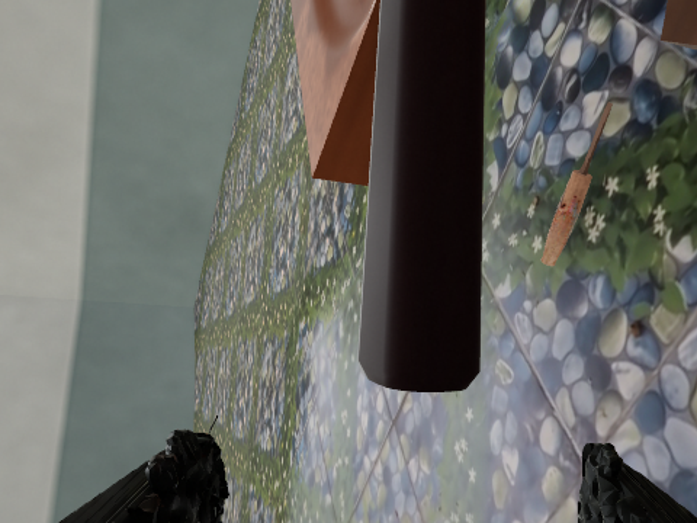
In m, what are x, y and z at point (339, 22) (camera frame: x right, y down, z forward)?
(-0.003, -0.070, 0.201)

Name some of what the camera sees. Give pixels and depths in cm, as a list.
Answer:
- chisel (567, 205): 76.7 cm

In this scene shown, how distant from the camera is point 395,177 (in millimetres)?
110

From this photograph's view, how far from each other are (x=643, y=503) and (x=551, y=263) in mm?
756

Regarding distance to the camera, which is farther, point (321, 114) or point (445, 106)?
point (321, 114)

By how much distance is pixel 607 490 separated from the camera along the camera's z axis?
0.082 m

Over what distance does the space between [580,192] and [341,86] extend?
24.91 inches

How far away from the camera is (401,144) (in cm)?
10.9

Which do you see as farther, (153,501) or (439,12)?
(439,12)

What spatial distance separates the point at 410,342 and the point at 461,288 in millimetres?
12

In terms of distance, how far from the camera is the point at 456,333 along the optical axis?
10.8cm

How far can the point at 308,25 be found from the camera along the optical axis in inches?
8.85

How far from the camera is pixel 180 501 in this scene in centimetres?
8.1

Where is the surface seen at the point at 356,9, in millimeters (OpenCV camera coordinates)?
(2, -68, 187)

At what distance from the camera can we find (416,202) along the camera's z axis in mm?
107

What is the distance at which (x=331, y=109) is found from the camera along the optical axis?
0.190 metres

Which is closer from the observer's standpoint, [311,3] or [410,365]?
[410,365]
